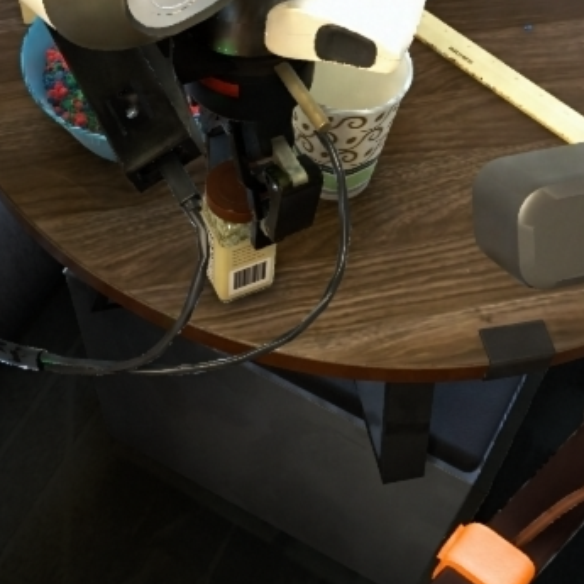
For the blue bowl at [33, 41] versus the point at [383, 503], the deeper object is the point at [383, 503].
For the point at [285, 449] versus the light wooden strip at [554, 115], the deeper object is the point at [285, 449].
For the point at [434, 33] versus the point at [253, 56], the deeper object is the point at [434, 33].
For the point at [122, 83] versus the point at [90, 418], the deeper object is the point at [90, 418].
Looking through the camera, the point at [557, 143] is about 82.6 centimeters away.
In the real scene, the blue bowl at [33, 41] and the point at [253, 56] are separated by 31.5 centimeters, point to point.
